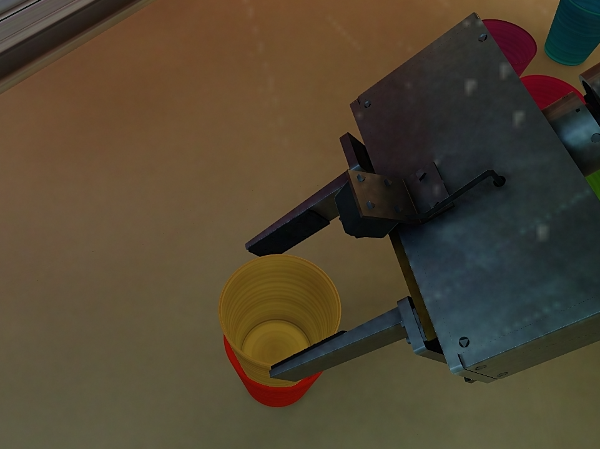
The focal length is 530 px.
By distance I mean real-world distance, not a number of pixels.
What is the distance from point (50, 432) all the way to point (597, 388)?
0.428 metres

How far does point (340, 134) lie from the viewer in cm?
57.5

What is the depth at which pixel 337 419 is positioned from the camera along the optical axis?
0.404 meters

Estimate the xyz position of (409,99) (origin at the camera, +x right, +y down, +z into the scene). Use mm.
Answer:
(59, -67, 281)

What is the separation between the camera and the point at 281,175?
0.537 m

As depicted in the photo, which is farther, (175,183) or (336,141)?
(336,141)

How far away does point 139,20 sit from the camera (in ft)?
2.178

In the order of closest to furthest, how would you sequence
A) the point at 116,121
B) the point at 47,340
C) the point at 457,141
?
the point at 457,141 → the point at 47,340 → the point at 116,121

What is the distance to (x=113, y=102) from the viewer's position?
58.0cm

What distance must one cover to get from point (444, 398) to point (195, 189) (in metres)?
0.296

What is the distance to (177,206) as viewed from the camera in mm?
507

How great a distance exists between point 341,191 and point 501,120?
81 mm

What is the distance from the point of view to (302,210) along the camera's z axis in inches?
12.52

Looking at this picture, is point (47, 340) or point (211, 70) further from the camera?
point (211, 70)

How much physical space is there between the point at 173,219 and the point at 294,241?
19.8 cm

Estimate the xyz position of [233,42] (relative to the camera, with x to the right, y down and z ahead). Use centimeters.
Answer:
(-8.2, -22.6, 65.2)

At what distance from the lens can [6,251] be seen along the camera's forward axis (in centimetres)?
46.9

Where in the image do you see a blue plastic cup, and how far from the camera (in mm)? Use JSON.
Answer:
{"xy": [595, 4], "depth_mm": 652}
